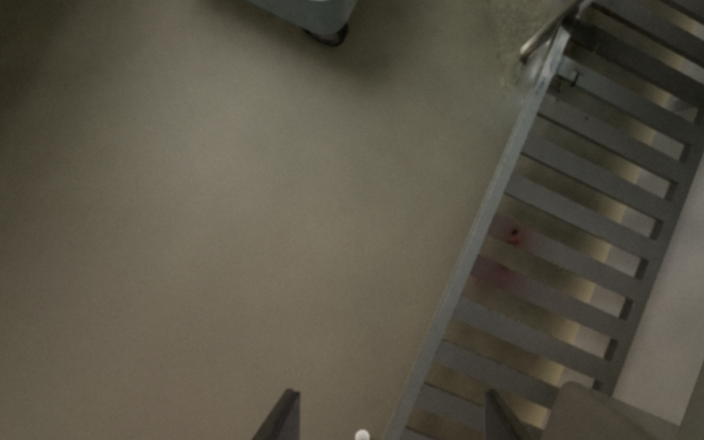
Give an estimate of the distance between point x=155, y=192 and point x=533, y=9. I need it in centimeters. Roughly 142.5 centimeters.
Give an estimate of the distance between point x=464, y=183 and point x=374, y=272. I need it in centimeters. Roughly 43.4 centimeters.
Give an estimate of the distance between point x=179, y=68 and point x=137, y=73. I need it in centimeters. Roughly 12.5 centimeters.
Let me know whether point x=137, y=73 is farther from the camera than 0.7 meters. Yes.
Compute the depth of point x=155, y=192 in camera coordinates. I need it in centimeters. Roughly 108.6 centimeters.
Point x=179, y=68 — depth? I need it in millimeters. Roughly 1083 millimeters.
